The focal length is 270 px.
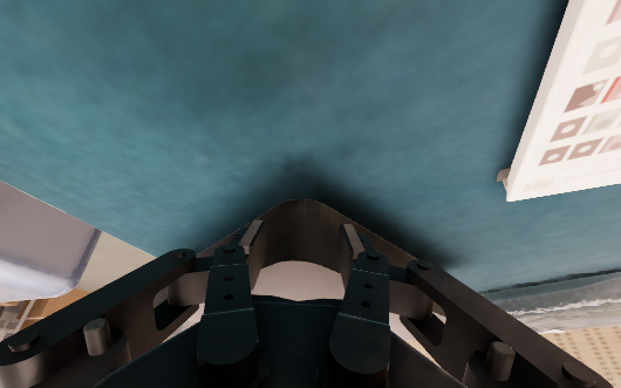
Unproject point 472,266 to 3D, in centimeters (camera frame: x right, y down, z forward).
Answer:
(20.1, 9.1, 34.2)

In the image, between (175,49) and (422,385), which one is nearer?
(422,385)

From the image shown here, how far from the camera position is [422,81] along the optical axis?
13.5cm

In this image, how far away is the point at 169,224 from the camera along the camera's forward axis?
0.250 m

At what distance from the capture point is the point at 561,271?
1.167 ft

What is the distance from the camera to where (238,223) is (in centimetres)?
24.9

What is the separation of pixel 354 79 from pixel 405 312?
0.106 metres

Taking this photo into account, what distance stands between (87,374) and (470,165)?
0.212 metres

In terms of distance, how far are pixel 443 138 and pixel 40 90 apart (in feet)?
0.726

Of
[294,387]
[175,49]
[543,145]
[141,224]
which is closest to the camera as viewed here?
[294,387]

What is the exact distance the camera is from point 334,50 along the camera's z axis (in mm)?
122

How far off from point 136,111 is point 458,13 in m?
0.160

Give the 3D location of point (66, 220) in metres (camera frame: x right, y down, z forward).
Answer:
(-0.360, 0.040, 0.378)

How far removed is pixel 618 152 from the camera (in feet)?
0.503

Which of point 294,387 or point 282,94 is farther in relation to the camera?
point 282,94

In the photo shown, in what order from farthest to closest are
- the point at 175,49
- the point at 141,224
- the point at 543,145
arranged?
the point at 141,224
the point at 543,145
the point at 175,49

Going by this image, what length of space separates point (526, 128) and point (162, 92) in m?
0.196

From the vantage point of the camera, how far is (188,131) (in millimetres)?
158

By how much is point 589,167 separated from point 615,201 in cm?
10.2

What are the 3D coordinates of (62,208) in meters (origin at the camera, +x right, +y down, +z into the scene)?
(-0.217, 0.012, 0.225)

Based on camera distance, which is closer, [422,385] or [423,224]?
[422,385]

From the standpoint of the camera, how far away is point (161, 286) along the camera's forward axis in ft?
0.284

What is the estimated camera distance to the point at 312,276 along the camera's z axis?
0.538ft
